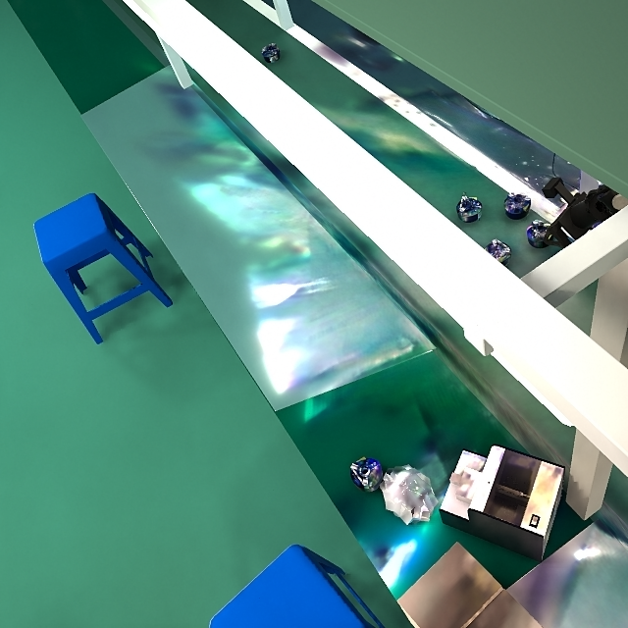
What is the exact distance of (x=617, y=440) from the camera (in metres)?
0.439

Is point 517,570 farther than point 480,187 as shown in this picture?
No

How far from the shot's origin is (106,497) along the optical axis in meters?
2.315

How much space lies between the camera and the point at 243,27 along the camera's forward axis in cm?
258.3

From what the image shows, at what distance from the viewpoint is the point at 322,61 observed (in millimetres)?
2298

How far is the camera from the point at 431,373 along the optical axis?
144.6cm

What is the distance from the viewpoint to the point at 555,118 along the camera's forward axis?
0.656 m

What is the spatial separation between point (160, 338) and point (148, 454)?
53.1 centimetres

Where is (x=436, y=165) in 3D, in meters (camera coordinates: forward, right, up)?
(1.838, 0.348, 0.424)

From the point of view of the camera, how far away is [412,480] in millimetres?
1268

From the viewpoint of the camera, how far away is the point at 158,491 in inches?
89.70

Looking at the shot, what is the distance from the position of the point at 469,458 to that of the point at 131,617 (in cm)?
137.0

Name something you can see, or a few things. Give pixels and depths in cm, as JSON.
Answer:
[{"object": "dark blue cylinder", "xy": [468, 212], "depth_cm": 165.1}]

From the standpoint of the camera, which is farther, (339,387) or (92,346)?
(92,346)

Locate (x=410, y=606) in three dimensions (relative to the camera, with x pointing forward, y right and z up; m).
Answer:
(1.033, 0.155, -0.469)

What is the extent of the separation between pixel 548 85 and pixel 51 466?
7.605ft

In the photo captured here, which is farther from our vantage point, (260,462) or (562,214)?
(260,462)

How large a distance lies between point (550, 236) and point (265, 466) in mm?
1232
